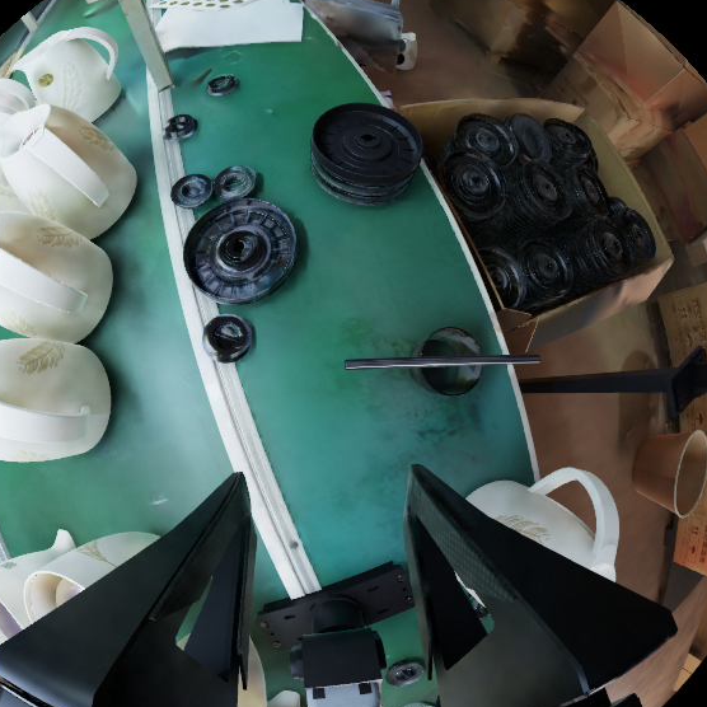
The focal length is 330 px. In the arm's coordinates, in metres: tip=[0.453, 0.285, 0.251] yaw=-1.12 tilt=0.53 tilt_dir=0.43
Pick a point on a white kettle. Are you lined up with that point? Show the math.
White kettle: pixel (73, 399)
Where the gripper would land: (317, 419)
Error right in the image ≈ -0.268 m
Error up in the image ≈ 0.032 m
Image right, in the arm's axes = (cos(yaw), sin(yaw)) = (cos(-1.12), sin(-1.12)) = (0.436, -0.900)
Image up, in the arm's axes = (-sin(yaw), cos(yaw)) = (0.900, 0.436)
Move = error right · image right + error up · image up = -0.268 · (0.436, -0.900) + 0.032 · (0.900, 0.436) = (-0.088, 0.255) m
Goal = tip + move = (0.453, 0.285) + (-0.088, 0.255) = (0.365, 0.540) m
Distance to move = √((-0.088)² + 0.255²) = 0.270 m
Lined up (within 0.02 m)? 0.270 ≥ 0.02, so no
